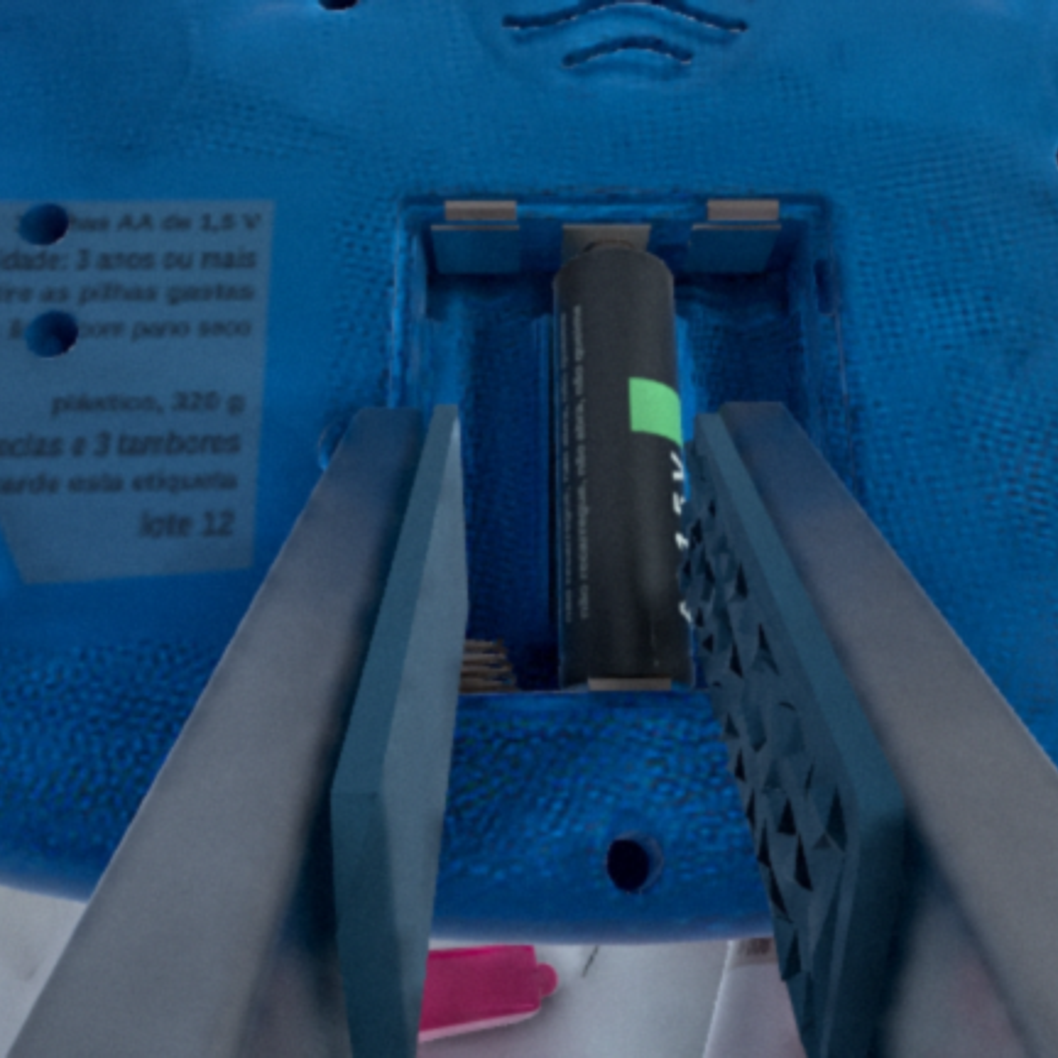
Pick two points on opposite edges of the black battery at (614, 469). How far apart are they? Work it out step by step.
Real span ≈ 1.4 cm
Endpoints: (556, 470), (682, 468)
Span in the image = √((682 - 556)² + (470 - 468)²) = 126 px
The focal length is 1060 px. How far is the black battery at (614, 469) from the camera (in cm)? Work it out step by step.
Depth = focal length · real span / span in the image = 1060 · 1.4 / 126 = 11.8 cm
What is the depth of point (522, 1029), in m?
0.521
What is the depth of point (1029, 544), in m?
0.108
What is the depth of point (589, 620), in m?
0.107
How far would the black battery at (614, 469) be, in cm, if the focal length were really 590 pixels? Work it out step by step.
Depth = focal length · real span / span in the image = 590 · 1.4 / 126 = 6.6 cm
